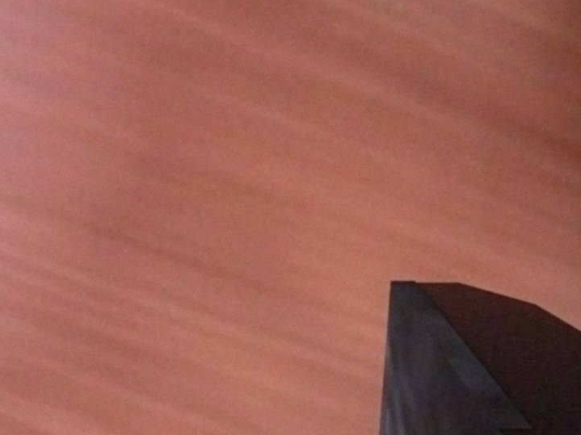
For the TCP to reach pixel 554,52, what translation is needed in the TCP frame? (Unit: inches) Number only. Positive means right and up and forward. [2.4, 0.8, 2.6]
How far should I advance the hand so its fingertips are level with pixel 363,219? (Unit: inches) Number only. 2.5
Is the pointing axis of your fingers within 0.8 inches of pixel 363,219? Yes or no? No.
